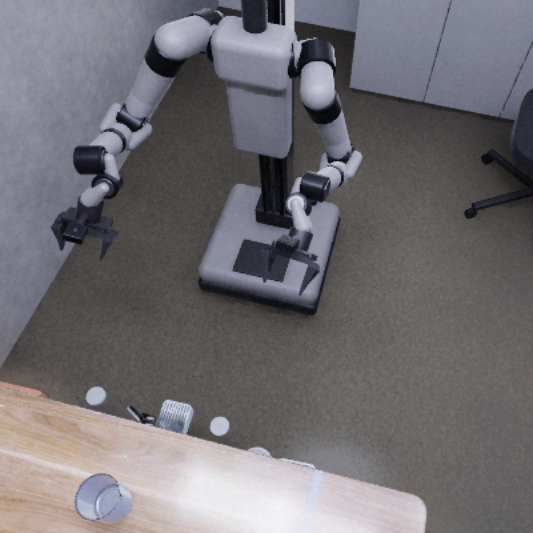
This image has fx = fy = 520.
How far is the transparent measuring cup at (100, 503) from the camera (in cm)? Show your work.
Real span ≈ 8.0 cm
Edge pixels: (89, 519), (116, 481)
Span in pixels = √((116 - 89)² + (519 - 481)²) = 47 px
Depth = focal length × real span / span in pixels = 520 × 8.0 / 47 = 88.5 cm
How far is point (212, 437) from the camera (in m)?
1.865
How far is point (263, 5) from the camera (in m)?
1.209
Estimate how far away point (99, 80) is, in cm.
215.2
